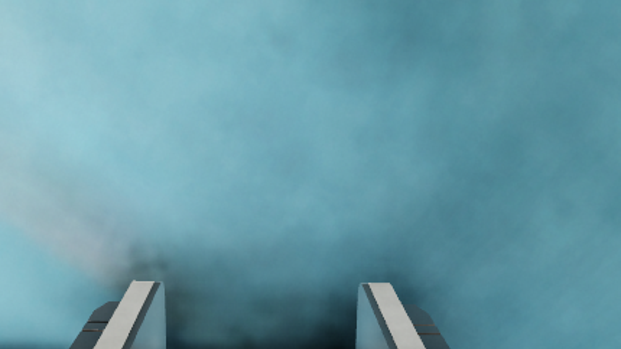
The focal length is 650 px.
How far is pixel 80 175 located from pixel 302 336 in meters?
0.07

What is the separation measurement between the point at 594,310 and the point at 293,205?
0.262 feet

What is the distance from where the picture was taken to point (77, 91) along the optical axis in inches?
5.74

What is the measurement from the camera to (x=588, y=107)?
15.7 cm

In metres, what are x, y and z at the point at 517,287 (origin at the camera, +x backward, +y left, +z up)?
(-0.165, -0.051, -0.028)

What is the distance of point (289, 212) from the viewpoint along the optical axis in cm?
15.6

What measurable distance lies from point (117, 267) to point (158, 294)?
0.02 m

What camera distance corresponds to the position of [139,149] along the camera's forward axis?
5.90 inches

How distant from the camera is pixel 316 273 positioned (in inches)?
6.30

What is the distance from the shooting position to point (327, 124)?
15.2cm

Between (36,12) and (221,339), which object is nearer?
(36,12)

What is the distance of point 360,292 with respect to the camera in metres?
0.15

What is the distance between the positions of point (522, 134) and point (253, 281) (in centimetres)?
7.3

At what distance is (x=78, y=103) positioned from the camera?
0.480ft

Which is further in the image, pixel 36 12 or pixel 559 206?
pixel 559 206

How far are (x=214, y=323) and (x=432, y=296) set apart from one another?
0.06 metres

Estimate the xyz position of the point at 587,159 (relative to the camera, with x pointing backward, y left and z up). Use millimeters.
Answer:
(-160, -65, 4)

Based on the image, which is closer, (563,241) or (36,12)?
(36,12)

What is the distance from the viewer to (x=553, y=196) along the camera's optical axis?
0.16m

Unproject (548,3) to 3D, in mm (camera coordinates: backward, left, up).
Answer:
(-151, -53, 39)

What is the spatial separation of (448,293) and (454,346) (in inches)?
0.57
